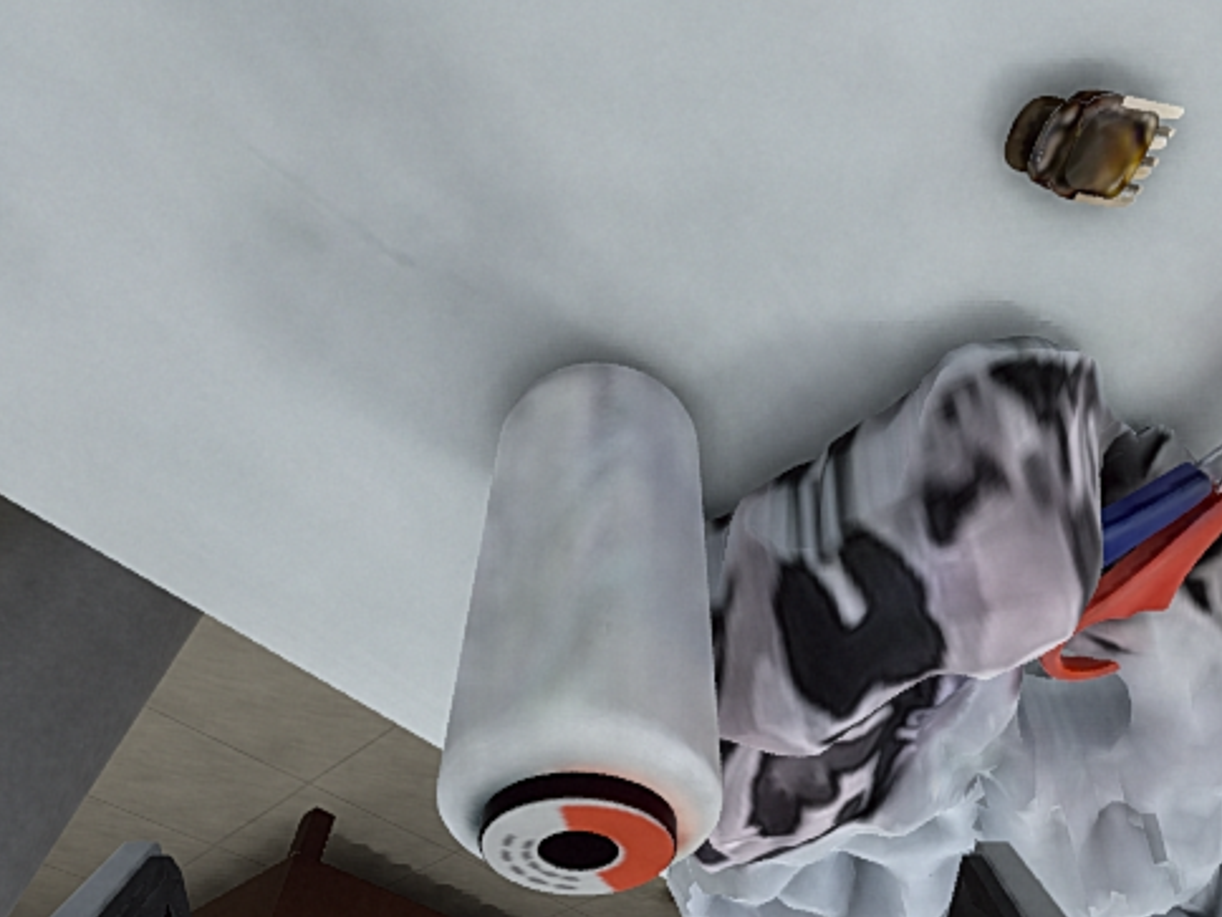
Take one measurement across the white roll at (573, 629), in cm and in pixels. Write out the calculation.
Physical size: about 4.2 cm
Edges: (464, 629), (711, 629)
Apparent size = 711 - 464 = 247 px
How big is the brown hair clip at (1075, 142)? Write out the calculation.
Physical size: about 2.9 cm
Edges: (1010, 127), (1158, 161)
Apparent size = sqrt((1158 - 1010)^2 + (161 - 127)^2) = 152 px
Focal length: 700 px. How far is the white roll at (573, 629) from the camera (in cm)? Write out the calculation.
Distance = focal length * physical size / apparent size = 700 * 4.2 / 247 = 11.9 cm
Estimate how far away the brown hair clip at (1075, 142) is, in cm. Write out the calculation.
Distance = focal length * physical size / apparent size = 700 * 2.9 / 152 = 13.4 cm
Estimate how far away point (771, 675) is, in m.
0.150
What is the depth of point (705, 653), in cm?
11.7
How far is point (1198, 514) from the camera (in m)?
0.167
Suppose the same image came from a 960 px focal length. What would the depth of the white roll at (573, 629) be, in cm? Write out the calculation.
Distance = focal length * physical size / apparent size = 960 * 4.2 / 247 = 16.3 cm
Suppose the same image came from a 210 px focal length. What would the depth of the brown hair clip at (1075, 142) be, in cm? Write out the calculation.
Distance = focal length * physical size / apparent size = 210 * 2.9 / 152 = 4.0 cm
